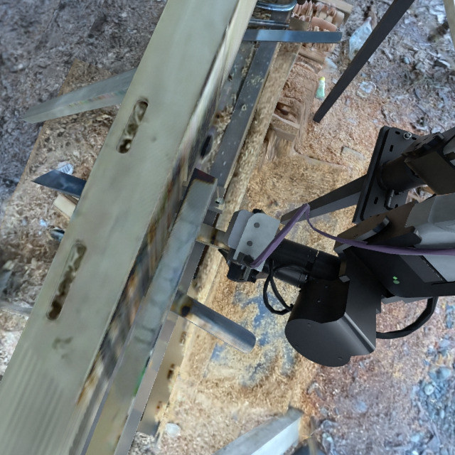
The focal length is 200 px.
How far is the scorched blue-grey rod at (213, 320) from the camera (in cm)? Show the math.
Real size ≈ 3.4 cm
Edge pixels: (207, 332), (218, 313)
Size in pixels = √((218 - 207)² + (332 - 313)²) = 22 px
Depth = focal length × real size / size in pixels = 200 × 3.4 / 22 = 30.9 cm
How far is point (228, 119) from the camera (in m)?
0.41
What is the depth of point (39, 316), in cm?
18.0
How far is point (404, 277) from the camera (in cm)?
18.4
